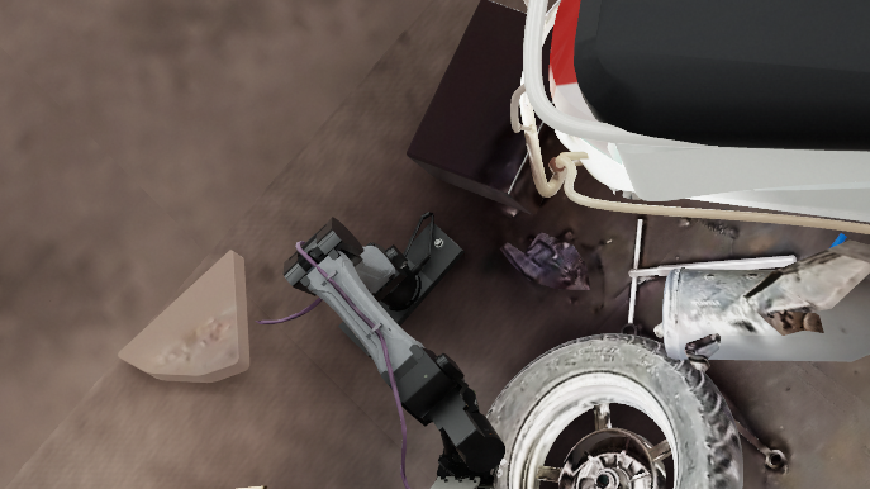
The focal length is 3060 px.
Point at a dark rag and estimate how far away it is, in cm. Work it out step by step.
Pixel: (547, 269)
Endpoints: (538, 283), (557, 239)
Span in pixels = sqrt((557 - 538)^2 + (283 - 239)^2) = 48 px
Real span: about 7.0 cm
Depth = focal length * real span / span in pixels = 3060 * 7.0 / 48 = 446.2 cm
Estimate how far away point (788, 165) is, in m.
3.48
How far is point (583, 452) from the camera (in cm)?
427.9
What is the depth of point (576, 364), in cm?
422.1
